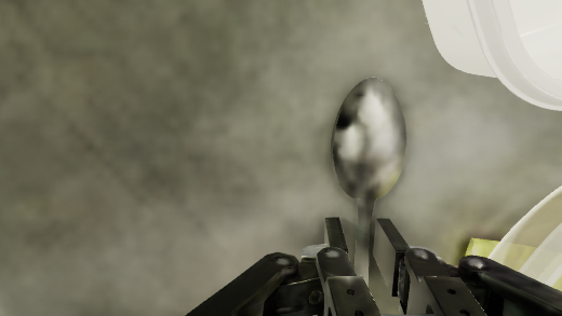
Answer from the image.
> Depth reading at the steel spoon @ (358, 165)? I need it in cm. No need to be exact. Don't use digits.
Fifteen centimetres.
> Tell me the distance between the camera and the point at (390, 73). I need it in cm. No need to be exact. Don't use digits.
Fifteen centimetres.
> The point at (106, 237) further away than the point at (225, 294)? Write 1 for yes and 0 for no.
1
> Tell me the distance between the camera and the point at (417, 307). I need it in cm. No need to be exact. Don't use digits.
Ten centimetres.
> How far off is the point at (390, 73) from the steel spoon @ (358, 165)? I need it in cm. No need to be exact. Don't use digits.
Five centimetres.
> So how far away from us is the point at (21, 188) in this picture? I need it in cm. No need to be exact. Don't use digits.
Seventeen centimetres.
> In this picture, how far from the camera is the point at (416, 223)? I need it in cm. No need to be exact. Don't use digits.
Seventeen centimetres.
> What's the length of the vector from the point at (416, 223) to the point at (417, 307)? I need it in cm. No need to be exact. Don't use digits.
Seven centimetres.
